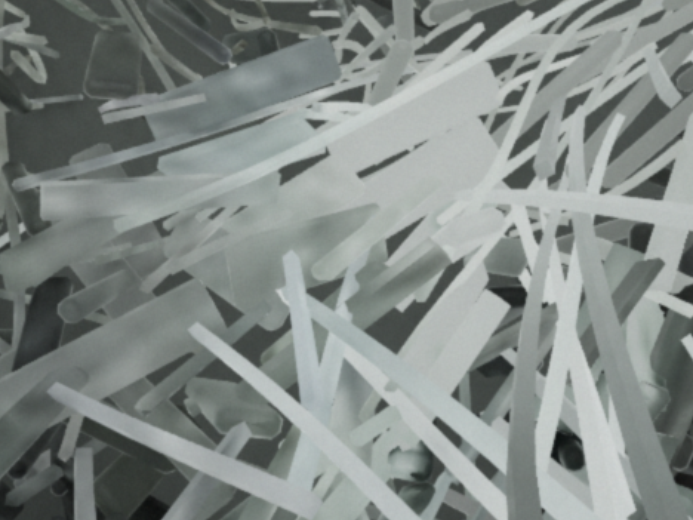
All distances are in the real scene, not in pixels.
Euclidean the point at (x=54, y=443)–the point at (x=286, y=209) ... 8.8 cm
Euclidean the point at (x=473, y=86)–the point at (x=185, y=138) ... 7.4 cm
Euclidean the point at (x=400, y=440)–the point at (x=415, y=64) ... 12.4 cm
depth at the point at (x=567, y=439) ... 14.7 cm
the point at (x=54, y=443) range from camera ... 22.0 cm
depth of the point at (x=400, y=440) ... 14.4 cm
